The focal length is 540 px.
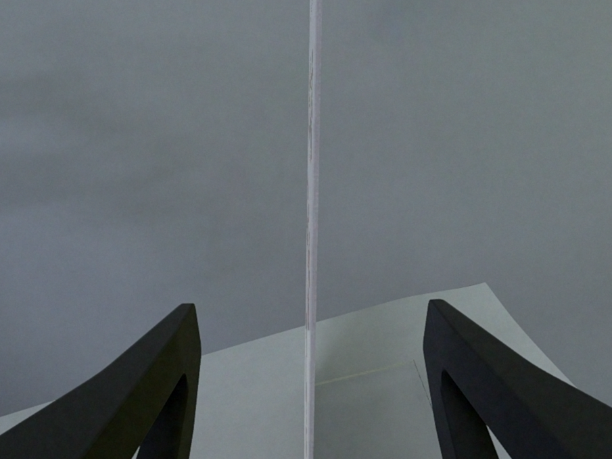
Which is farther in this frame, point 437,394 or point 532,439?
point 437,394

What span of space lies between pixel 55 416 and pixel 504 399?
0.06 m

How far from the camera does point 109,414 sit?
2.67 inches

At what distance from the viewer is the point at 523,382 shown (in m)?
0.07

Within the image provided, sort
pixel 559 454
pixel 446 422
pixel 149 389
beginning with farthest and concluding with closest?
1. pixel 446 422
2. pixel 149 389
3. pixel 559 454

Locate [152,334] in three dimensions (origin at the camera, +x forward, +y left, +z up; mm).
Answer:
(94, 27, -18)

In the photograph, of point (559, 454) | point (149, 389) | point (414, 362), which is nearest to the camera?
point (559, 454)

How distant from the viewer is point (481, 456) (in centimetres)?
9.7

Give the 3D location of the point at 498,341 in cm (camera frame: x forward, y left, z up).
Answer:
(8.9, -3.2, -1.8)

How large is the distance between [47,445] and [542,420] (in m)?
0.06

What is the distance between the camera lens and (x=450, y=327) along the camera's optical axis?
97mm

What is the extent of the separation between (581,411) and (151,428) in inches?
2.85

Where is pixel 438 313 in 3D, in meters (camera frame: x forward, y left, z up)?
(0.105, -0.026, -0.016)

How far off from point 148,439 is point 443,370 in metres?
0.06

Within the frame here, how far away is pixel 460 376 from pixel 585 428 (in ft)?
0.10

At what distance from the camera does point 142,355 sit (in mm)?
86

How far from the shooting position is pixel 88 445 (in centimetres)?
6.1

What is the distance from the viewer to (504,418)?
0.07m

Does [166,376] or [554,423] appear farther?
[166,376]

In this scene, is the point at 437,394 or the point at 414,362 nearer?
the point at 437,394

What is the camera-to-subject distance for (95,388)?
7.5 cm

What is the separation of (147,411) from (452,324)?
0.05 m

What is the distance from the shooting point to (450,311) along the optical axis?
0.10 metres
